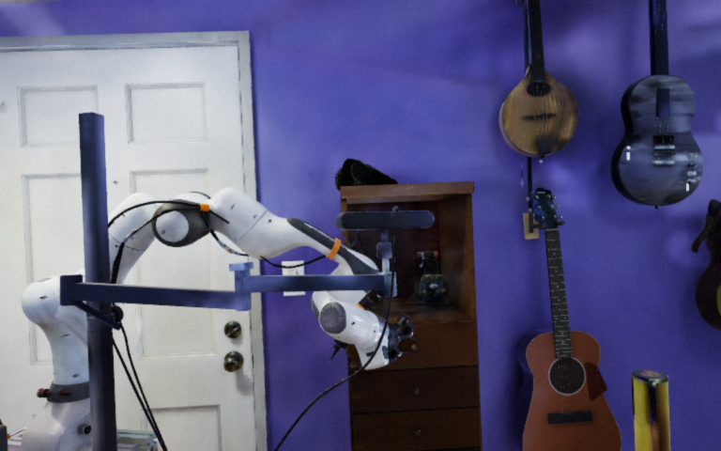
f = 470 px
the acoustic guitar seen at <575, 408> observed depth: 161 centimetres
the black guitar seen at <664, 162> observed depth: 161 centimetres
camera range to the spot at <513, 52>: 176 centimetres
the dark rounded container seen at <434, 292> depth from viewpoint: 155 centimetres
